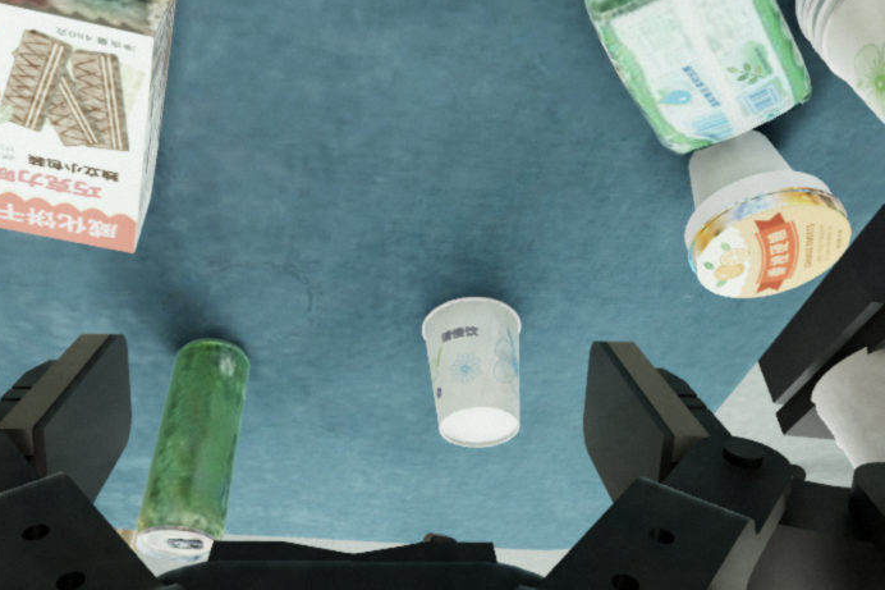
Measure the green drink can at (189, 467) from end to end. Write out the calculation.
True span ≈ 15.2 cm
Edge pixels: (175, 561), (210, 338)
Apparent span = sqrt((210 - 175)^2 + (561 - 338)^2) = 226 px
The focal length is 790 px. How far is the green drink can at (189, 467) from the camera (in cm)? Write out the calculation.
Depth = focal length * true span / apparent span = 790 * 15.2 / 226 = 53.1 cm
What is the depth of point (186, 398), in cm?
55.2
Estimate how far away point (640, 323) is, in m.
0.578
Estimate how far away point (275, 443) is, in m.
0.709
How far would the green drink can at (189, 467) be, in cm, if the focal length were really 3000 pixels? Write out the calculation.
Depth = focal length * true span / apparent span = 3000 * 15.2 / 226 = 201.8 cm
